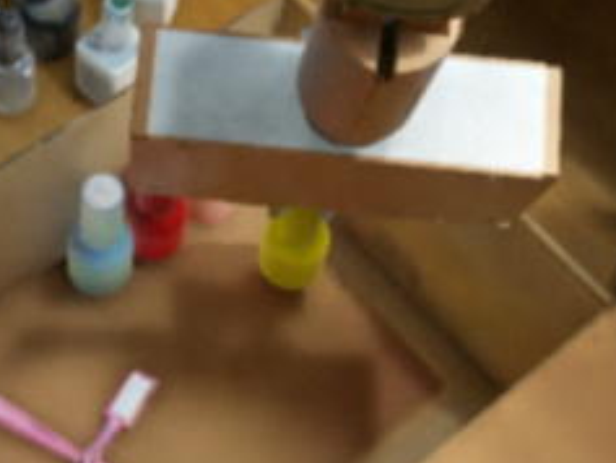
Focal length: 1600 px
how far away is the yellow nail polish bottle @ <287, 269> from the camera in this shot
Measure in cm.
75.9

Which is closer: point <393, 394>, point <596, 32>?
point <393, 394>

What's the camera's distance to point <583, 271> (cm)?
68.5

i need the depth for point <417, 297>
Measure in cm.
80.9

